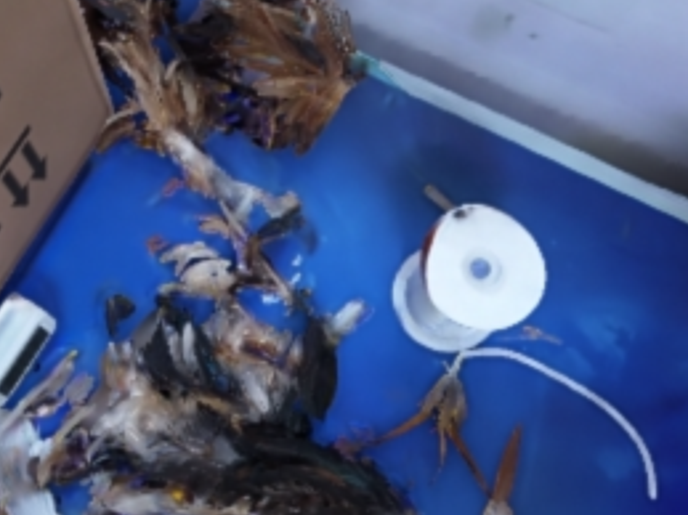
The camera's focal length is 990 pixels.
### Check: the scattered feathers near <136, 399> nearer than 70 inches to camera? Reply YES or NO.
YES.

### Measure the straight-line distance from the scattered feathers near <136, 399> to the brown feather bundles near <266, 46>.
13.1 inches.

### How far does the camera sit from pixel <99, 423>?
32.0 inches.

### What is the depth value of the brown feather bundles near <266, 46>?
34.9 inches.

### Between pixel <269, 402> and pixel <99, 54>, what's the distance?
13.1 inches.

### How far does the camera sit from pixel <99, 54>?
32.9 inches.

